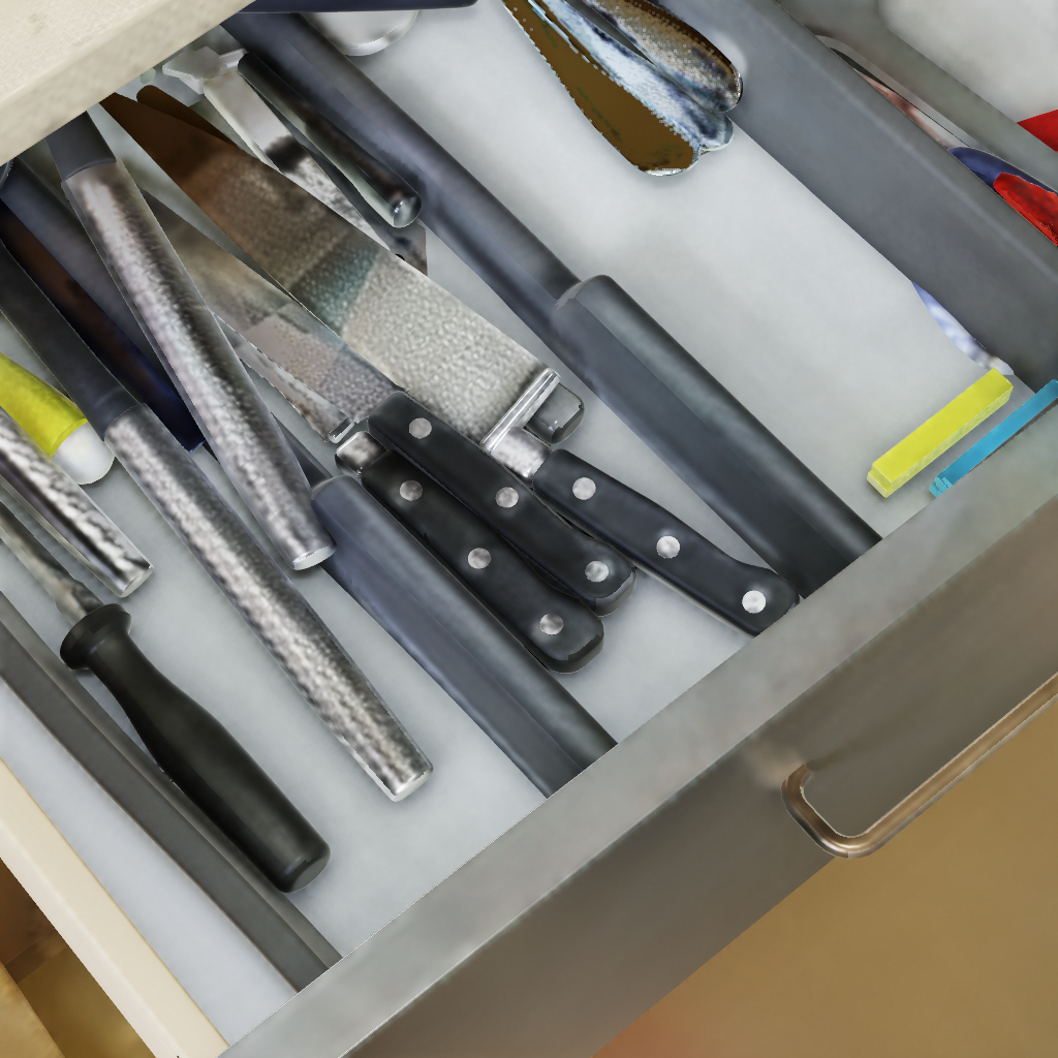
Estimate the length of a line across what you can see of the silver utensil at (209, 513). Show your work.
Physical size ≈ 1.9 cm
Edges: (179, 537), (226, 500)
Size in pixels = sqrt((226 - 179)^2 + (537 - 500)^2) = 60 px
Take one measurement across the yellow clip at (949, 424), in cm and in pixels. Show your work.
Physical size ≈ 5.9 cm
Edges: (873, 485), (1006, 379)
Size in pixels = sqrt((1006 - 873)^2 + (485 - 379)^2) = 170 px
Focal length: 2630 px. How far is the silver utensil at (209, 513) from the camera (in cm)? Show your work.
Depth = focal length * physical size / size in pixels = 2630 * 1.9 / 60 = 83.3 cm
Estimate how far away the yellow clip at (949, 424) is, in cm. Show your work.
Depth = focal length * physical size / size in pixels = 2630 * 5.9 / 170 = 91.3 cm
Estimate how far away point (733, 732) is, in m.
0.679
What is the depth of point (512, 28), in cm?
96.6
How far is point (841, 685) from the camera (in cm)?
70.3
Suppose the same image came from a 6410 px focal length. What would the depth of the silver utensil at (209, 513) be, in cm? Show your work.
Depth = focal length * physical size / size in pixels = 6410 * 1.9 / 60 = 203.0 cm
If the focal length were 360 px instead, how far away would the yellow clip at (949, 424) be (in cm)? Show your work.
Depth = focal length * physical size / size in pixels = 360 * 5.9 / 170 = 12.5 cm
